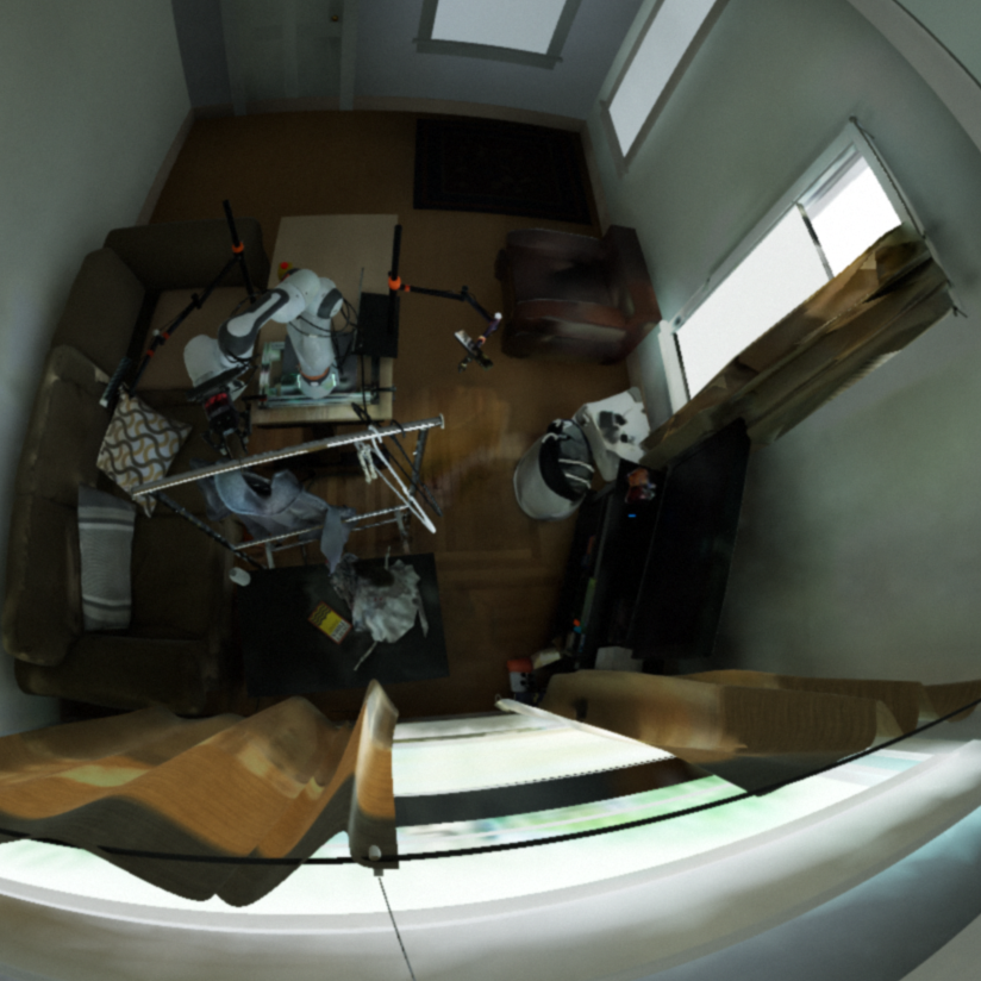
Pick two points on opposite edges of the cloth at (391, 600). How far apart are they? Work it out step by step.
Physical size ≈ 37.9 cm
Opposite edges: (337, 593), (422, 605)
Apparent size = √((422 − 337)² + (605 − 593)²) = 86 px
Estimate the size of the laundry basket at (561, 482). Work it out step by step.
Physical size ≈ 53.3 cm
Opposite edges: (525, 512), (586, 437)
Apparent size = √((586 − 525)² + (512 − 437)²) = 97 px
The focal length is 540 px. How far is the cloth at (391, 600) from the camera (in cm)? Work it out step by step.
Depth = focal length × physical size / apparent size = 540 × 37.9 / 86 = 238.0 cm
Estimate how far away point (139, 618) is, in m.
1.974
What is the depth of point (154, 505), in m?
2.050
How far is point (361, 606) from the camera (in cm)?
221.4
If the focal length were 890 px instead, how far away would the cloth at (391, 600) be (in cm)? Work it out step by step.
Depth = focal length × physical size / apparent size = 890 × 37.9 / 86 = 392.2 cm
